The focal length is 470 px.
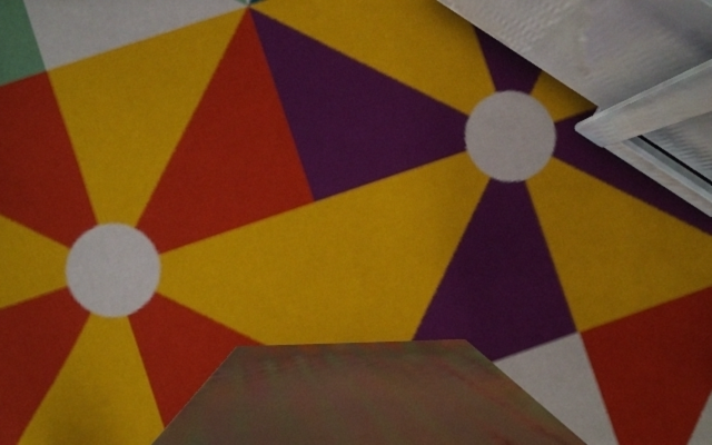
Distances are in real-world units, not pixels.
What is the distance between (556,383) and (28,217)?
0.250 meters

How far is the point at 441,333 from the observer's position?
0.700 ft

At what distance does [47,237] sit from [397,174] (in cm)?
16.0

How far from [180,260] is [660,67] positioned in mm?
204

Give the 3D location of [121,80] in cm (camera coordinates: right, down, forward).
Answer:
(-10.6, -6.4, 21.3)

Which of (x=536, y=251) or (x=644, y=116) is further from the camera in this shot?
(x=536, y=251)

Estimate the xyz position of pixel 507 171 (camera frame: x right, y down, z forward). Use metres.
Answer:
(0.070, -0.023, 0.216)

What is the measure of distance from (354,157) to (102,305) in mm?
131

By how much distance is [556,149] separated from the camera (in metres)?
0.217

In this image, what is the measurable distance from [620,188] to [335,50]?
146 mm

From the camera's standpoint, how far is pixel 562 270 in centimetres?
21.5

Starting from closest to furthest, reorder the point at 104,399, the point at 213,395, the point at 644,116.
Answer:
the point at 213,395 < the point at 644,116 < the point at 104,399

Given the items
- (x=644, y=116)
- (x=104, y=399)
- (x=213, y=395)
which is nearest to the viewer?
(x=213, y=395)

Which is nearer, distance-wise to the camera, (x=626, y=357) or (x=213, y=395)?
(x=213, y=395)

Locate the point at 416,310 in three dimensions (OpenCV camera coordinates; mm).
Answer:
(27, 40, 213)

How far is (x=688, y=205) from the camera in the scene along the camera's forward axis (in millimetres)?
217

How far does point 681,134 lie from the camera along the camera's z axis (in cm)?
19.2

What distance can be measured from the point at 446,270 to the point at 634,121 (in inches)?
3.77

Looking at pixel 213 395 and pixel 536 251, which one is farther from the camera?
pixel 536 251

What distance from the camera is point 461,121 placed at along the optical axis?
0.216 m

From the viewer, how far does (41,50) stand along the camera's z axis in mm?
212

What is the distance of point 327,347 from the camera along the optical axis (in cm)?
11.5

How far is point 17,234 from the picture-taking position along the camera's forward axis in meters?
0.210
